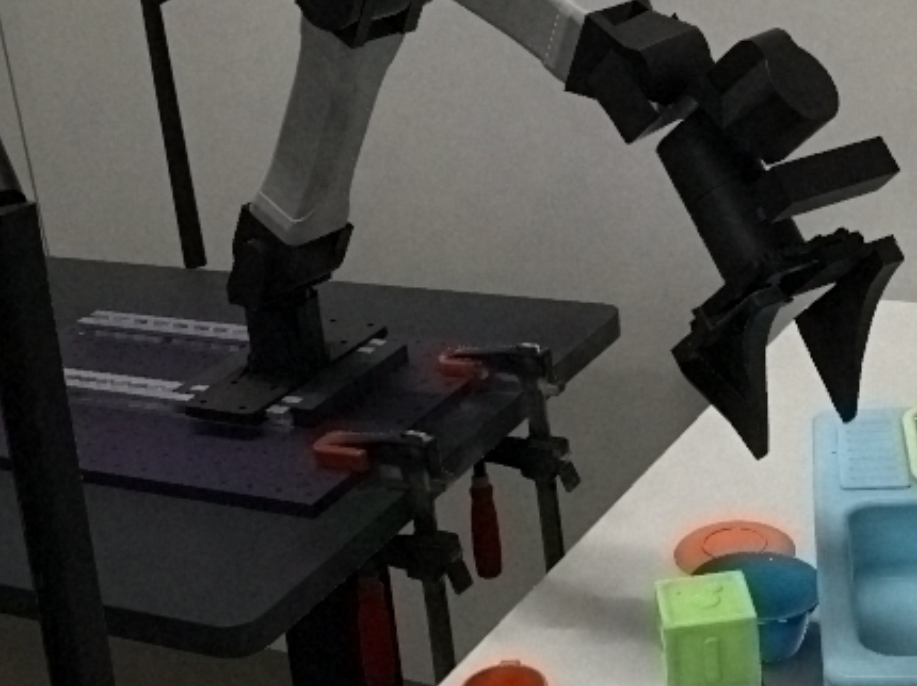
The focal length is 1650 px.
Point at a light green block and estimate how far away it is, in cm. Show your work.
Position in the image: (719, 635)
Edges: (659, 644), (758, 631)
Apparent size = sqrt((758 - 659)^2 + (644 - 631)^2) = 100 px
Real size ≈ 6.0 cm
Distance from the camera = focal length * real size / apparent size = 1650 * 6.0 / 100 = 99.0 cm
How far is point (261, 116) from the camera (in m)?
2.13
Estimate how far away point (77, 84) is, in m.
2.26
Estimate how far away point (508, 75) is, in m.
1.95
